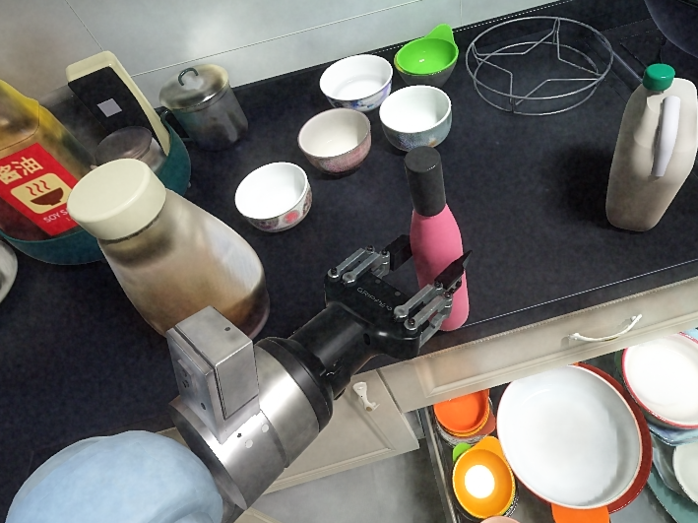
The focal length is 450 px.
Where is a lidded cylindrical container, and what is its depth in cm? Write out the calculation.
Location: (189, 92)
Edge pixels: (182, 70), (217, 151)
Size in the image = √((217 - 182)² + (151 - 70)²) = 88 px
Actual size ≈ 14.1 cm
Distance = focal length × actual size / size in the image = 450 × 14.1 / 88 = 72.1 cm
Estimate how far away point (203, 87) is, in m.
0.712
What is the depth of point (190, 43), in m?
0.748
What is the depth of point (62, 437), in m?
0.512
